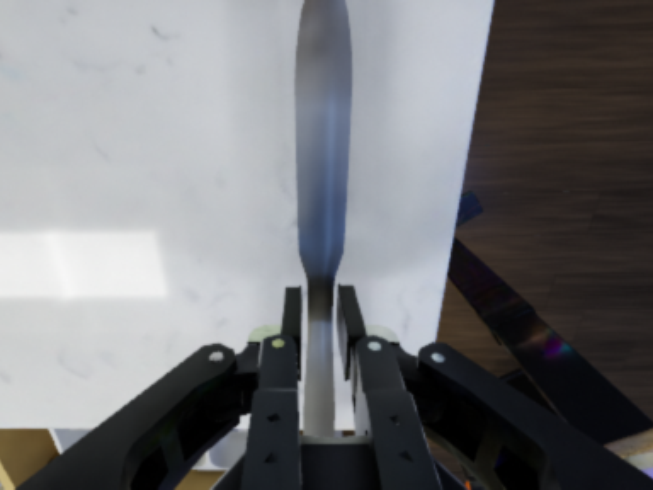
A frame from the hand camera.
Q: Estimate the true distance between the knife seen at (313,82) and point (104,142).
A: Roughly 10 cm
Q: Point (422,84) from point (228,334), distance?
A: Roughly 16 cm
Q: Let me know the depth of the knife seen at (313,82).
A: Roughly 11 cm
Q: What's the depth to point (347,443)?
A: Roughly 8 cm
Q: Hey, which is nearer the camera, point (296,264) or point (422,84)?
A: Point (422,84)
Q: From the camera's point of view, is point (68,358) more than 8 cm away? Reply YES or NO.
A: YES
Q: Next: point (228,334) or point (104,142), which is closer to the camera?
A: Point (104,142)
